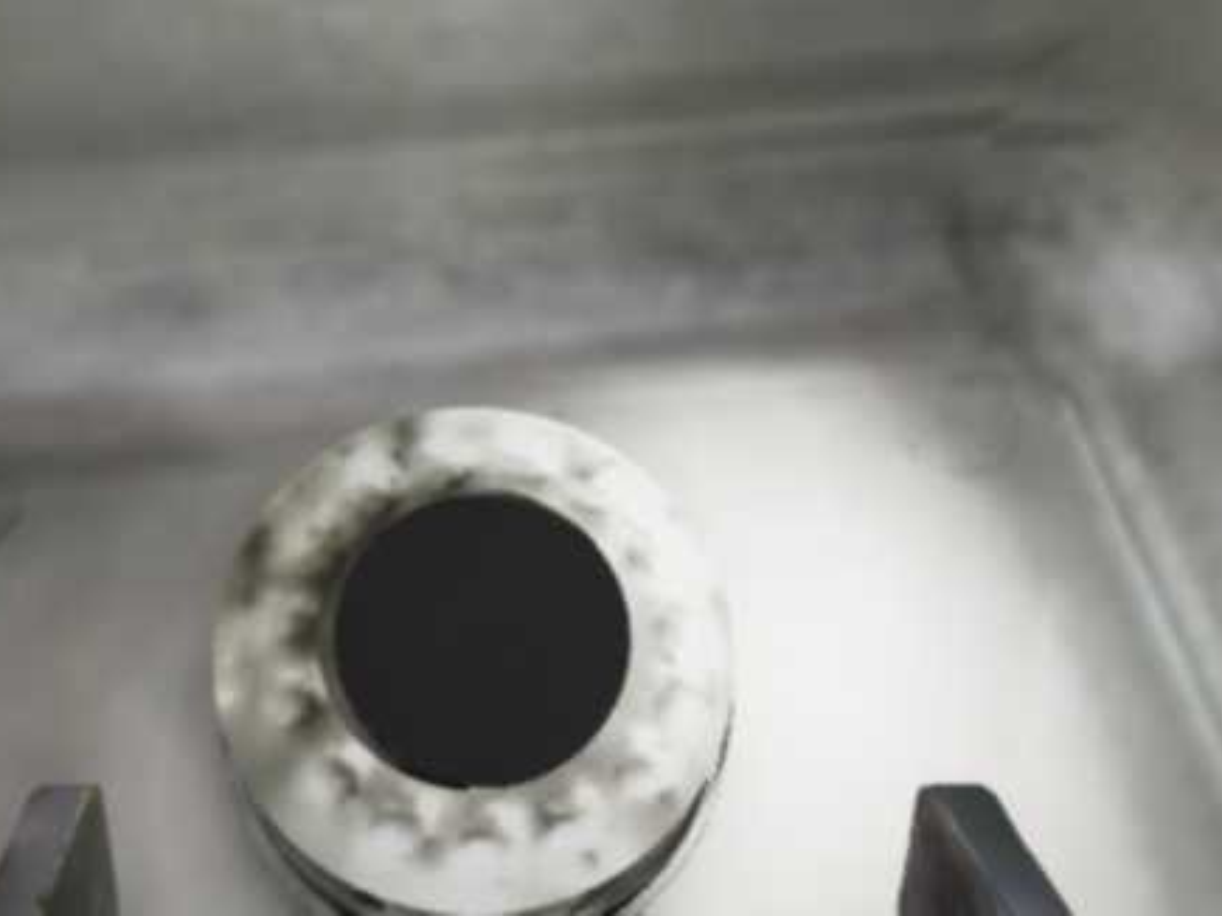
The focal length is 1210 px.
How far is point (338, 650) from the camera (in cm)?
16.7
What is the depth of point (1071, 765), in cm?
19.3
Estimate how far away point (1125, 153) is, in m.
0.22
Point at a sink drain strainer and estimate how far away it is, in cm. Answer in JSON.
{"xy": [414, 731], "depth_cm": 16.2}
